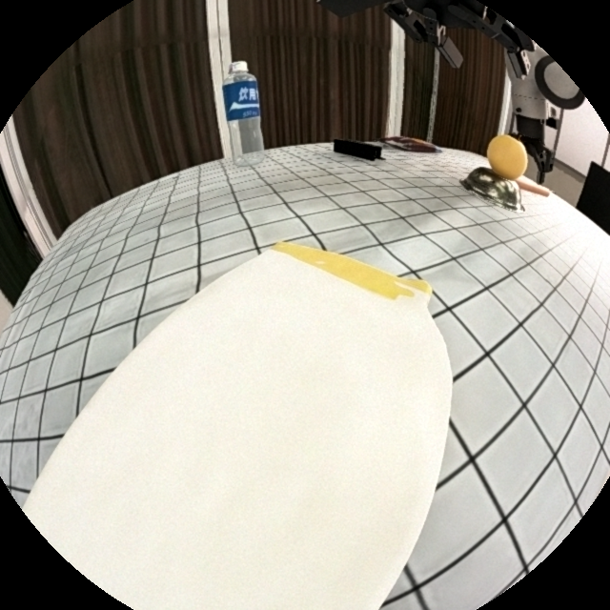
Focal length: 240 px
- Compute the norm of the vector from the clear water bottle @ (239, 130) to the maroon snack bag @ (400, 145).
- 39.2cm
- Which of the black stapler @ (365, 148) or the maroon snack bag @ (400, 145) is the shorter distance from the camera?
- The black stapler
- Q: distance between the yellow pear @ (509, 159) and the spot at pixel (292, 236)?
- 36.1cm
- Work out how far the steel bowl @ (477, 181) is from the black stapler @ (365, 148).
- 20.9cm
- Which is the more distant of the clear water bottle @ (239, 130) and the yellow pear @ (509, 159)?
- The clear water bottle
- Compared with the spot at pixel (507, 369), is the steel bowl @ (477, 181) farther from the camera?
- Yes
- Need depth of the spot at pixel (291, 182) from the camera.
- 29.4cm
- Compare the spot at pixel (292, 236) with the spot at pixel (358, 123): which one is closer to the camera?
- The spot at pixel (292, 236)
